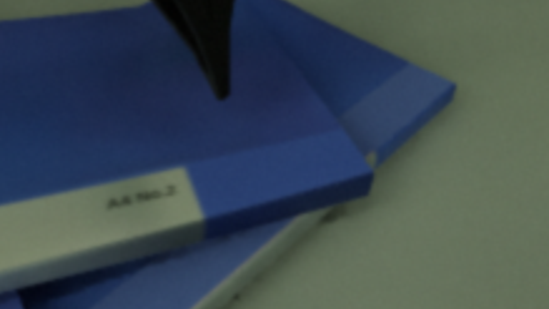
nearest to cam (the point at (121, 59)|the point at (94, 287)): point at (94, 287)
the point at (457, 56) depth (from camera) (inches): 16.5
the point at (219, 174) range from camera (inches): 11.1
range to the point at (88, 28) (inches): 15.6
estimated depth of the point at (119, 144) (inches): 11.6
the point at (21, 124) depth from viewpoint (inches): 11.9
